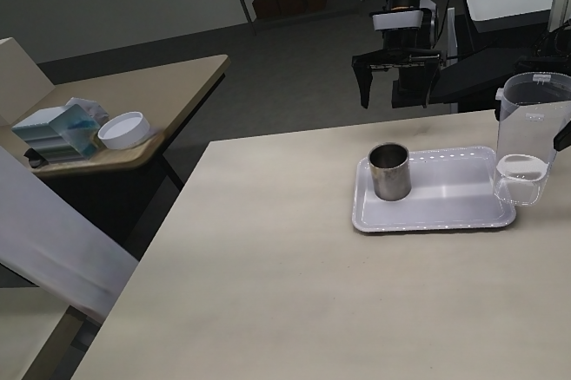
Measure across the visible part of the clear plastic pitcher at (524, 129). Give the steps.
True size ≈ 17.5 cm
Opposite edges: (494, 196), (551, 72)
Apparent size = √((551 - 494)² + (196 - 72)²) = 136 px
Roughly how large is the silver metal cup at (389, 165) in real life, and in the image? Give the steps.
True size ≈ 10.5 cm
Opposite edges: (387, 142), (392, 201)
Apparent size = √((392 - 387)² + (201 - 142)²) = 59 px
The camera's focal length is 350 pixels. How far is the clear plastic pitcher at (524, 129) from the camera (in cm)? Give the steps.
Depth = focal length · true size / apparent size = 350 · 17.5 / 136 = 45.0 cm
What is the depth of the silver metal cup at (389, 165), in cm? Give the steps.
Depth = focal length · true size / apparent size = 350 · 10.5 / 59 = 62.3 cm
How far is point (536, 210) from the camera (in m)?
0.556
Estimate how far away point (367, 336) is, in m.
0.475
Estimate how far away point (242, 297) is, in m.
0.560
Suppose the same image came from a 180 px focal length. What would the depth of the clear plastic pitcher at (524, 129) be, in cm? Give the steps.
Depth = focal length · true size / apparent size = 180 · 17.5 / 136 = 23.2 cm
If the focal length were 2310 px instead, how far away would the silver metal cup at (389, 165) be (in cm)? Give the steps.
Depth = focal length · true size / apparent size = 2310 · 10.5 / 59 = 411.1 cm
